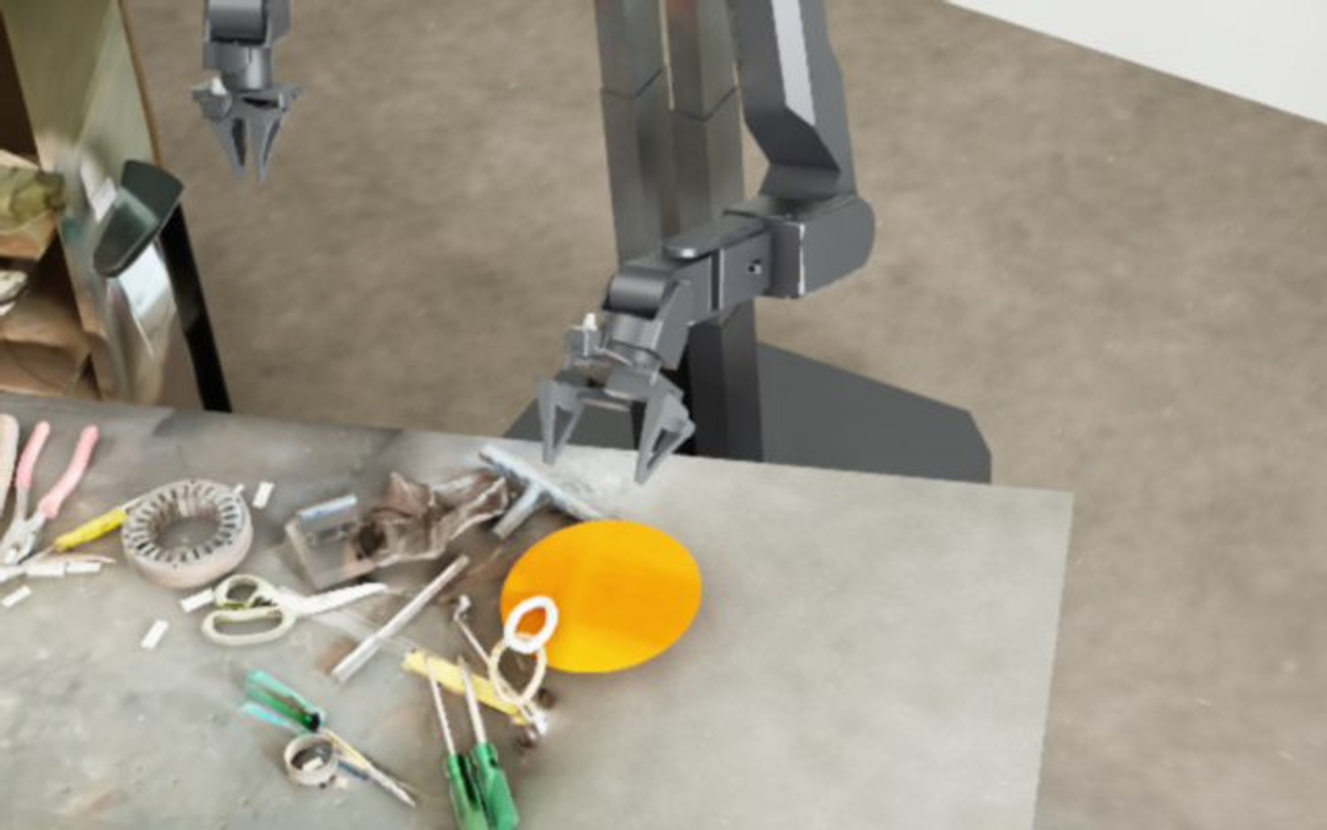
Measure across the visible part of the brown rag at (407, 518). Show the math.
Physical span ≈ 13.3 cm
Edges: (362, 520), (490, 517)
Apparent span = √((490 - 362)² + (520 - 517)²) = 128 px
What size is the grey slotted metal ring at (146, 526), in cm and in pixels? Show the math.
Physical span ≈ 12.9 cm
Edges: (124, 549), (248, 518)
Apparent span = √((248 - 124)² + (549 - 518)²) = 128 px
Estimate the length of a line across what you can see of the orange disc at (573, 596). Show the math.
Physical span ≈ 19.7 cm
Edges: (501, 596), (700, 596)
Apparent span = 700 - 501 = 199 px
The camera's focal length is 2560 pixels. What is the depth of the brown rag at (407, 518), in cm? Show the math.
Depth = focal length · physical span / apparent span = 2560 · 13.3 / 128 = 266.0 cm
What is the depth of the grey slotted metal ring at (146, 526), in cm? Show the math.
Depth = focal length · physical span / apparent span = 2560 · 12.9 / 128 = 258.0 cm
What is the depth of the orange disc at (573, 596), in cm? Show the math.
Depth = focal length · physical span / apparent span = 2560 · 19.7 / 199 = 253.4 cm
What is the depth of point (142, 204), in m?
3.190
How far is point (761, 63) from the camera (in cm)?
256.7
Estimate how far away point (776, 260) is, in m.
2.589
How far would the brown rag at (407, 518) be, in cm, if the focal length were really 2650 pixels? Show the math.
Depth = focal length · physical span / apparent span = 2650 · 13.3 / 128 = 275.4 cm
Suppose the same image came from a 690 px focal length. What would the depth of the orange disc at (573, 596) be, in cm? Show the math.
Depth = focal length · physical span / apparent span = 690 · 19.7 / 199 = 68.3 cm
